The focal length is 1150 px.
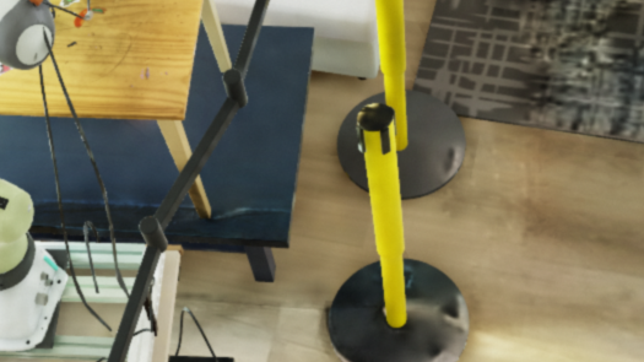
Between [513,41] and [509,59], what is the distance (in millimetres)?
64

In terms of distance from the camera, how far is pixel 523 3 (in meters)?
3.38

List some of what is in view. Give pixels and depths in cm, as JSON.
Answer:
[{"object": "barrier post", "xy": [372, 136], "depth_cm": 214.6}]

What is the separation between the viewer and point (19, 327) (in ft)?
7.09

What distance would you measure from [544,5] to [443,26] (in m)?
0.30

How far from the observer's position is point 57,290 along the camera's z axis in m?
2.24

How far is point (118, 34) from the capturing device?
2320 millimetres

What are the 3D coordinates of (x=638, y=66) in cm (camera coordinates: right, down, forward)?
(88.2, -31.8, 325.0)

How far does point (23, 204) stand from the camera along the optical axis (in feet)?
6.34

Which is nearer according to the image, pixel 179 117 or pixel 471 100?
pixel 179 117

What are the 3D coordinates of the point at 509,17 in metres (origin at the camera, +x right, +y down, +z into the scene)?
(0.544, -0.473, 3.364)

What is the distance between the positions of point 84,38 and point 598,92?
1.54 metres

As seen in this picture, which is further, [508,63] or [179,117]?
[508,63]

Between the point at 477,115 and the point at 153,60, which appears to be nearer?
the point at 153,60

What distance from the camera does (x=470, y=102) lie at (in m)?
3.24

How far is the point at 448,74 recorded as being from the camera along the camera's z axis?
10.797 ft

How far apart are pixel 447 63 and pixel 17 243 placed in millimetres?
1588

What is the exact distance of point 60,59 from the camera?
2303 mm
